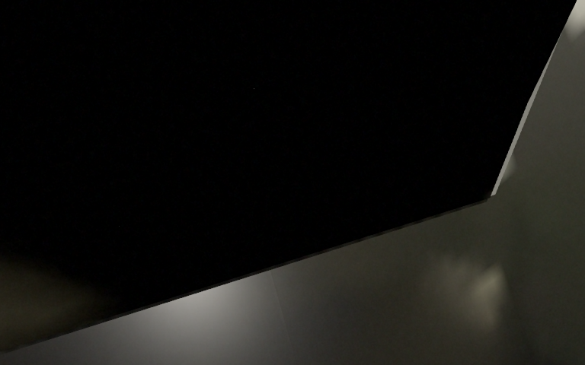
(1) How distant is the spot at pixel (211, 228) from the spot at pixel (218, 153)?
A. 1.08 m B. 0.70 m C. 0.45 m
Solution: C
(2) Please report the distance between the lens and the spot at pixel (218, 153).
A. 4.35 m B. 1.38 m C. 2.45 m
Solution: B
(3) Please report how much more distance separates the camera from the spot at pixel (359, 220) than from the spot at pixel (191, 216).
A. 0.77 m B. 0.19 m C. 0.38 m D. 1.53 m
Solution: C
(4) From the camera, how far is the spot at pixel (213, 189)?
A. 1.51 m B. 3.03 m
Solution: A
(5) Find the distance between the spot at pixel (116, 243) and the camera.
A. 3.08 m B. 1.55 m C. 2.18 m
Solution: B
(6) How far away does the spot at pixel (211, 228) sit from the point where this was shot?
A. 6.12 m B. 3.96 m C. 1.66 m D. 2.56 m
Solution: C
